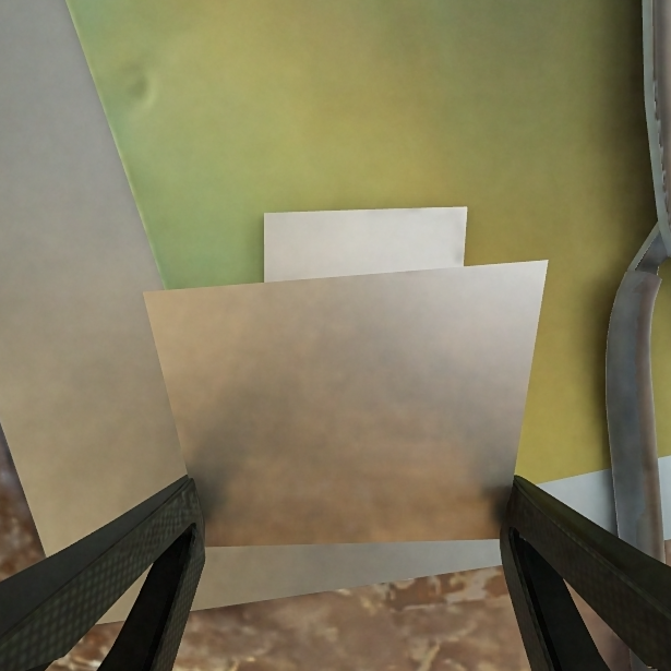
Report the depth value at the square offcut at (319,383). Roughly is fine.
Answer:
0.08 m.
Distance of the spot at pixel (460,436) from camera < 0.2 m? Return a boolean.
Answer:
True
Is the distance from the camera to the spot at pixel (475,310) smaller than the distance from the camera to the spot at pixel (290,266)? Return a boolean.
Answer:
True
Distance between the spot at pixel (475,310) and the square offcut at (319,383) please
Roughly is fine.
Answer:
0.03 m.
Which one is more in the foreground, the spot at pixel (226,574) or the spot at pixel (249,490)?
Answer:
The spot at pixel (249,490).
